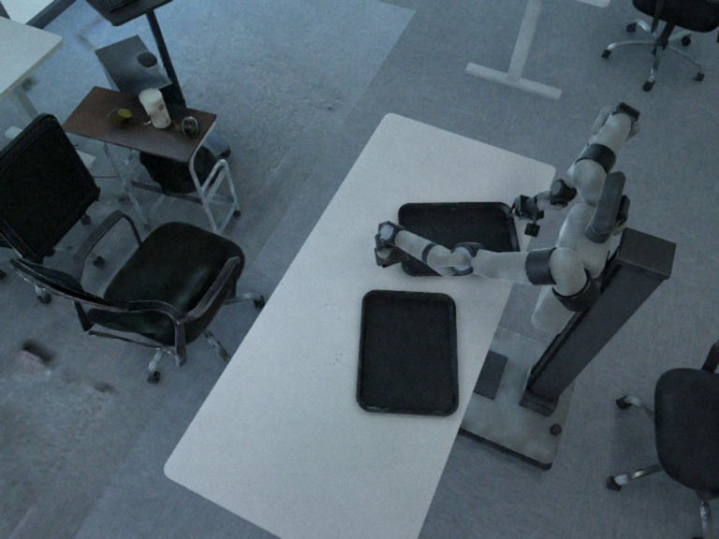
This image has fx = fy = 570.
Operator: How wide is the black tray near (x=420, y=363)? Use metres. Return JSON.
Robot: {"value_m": 0.31}
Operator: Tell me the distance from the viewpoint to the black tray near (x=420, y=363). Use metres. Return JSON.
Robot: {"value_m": 1.77}
